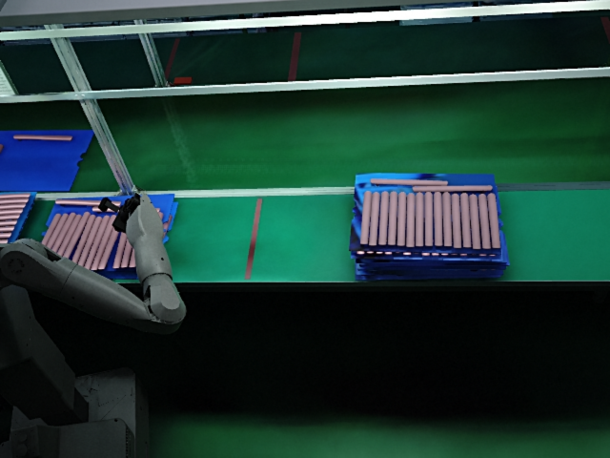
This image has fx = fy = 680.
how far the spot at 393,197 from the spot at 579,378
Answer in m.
~1.20 m
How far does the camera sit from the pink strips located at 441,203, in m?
~2.32 m
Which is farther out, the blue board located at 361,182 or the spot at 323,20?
the blue board located at 361,182
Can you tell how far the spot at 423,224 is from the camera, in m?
~2.26 m
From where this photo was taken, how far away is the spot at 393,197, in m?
~2.35 m
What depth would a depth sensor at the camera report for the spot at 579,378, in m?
~2.81 m
